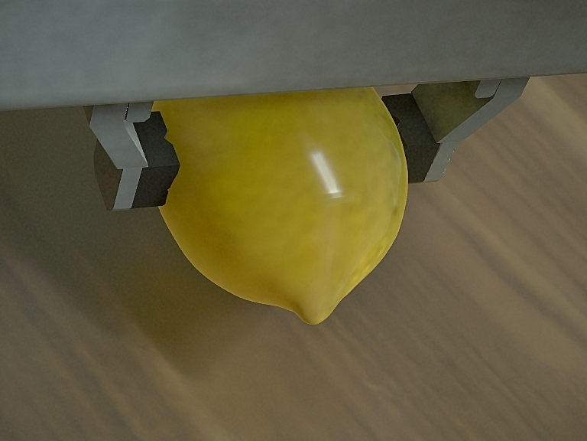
depth to the spot at (158, 355): 42 cm
depth to the spot at (455, 5): 36 cm
depth of the spot at (111, 437): 40 cm
Euclidean distance the spot at (584, 377) to the spot at (158, 355): 12 cm
depth reading for the spot at (563, 352): 46 cm
straight-line distance the spot at (455, 5) to the spot at (563, 352): 13 cm
range to the spot at (534, 240): 48 cm
